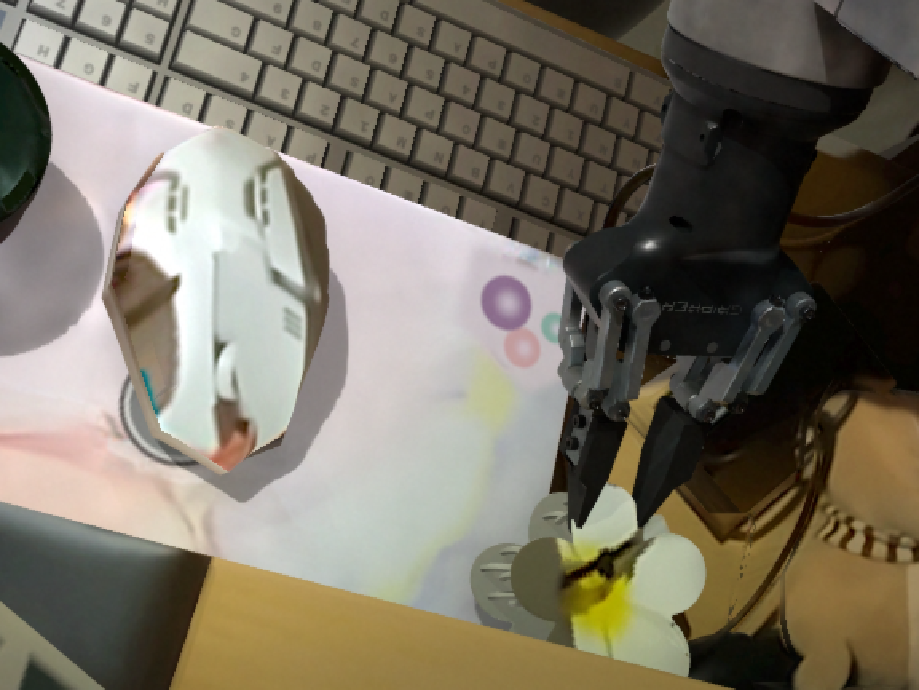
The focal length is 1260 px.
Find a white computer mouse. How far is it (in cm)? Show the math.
Location: (243, 267)
Edges: (163, 442), (262, 145)
Span in the image = sqrt((262 - 163)^2 + (442 - 145)^2) = 313 px
Physical span: about 12.1 cm
Distance from the camera = focal length * physical span / span in the image = 1260 * 12.1 / 313 = 48.7 cm
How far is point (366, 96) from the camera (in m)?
0.590
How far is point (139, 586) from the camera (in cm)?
18.6
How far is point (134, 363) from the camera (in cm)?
48.1
